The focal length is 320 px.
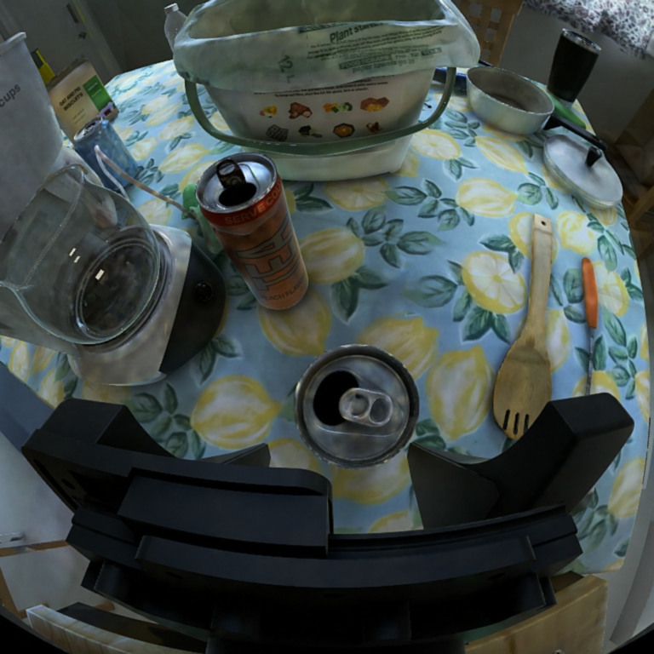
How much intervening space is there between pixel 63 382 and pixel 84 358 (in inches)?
4.41

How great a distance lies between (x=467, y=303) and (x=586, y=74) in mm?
591

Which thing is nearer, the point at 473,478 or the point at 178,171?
the point at 473,478

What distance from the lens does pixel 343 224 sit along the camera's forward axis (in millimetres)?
350

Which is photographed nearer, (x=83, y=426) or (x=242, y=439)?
(x=83, y=426)

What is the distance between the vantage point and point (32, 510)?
0.911 meters

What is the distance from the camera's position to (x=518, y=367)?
0.896ft

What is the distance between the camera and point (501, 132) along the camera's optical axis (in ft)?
1.307

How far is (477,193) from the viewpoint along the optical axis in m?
0.355

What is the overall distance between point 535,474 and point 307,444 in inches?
3.69

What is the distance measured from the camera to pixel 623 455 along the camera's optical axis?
22.8 centimetres

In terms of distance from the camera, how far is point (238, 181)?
18.4cm

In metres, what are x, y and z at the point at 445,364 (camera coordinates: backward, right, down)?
(-0.287, 0.112, 0.036)

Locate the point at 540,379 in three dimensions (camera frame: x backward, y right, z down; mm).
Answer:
(-265, 209, 51)

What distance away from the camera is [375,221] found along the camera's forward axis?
348 millimetres

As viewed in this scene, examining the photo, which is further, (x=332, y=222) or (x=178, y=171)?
(x=178, y=171)

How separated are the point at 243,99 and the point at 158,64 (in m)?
0.804
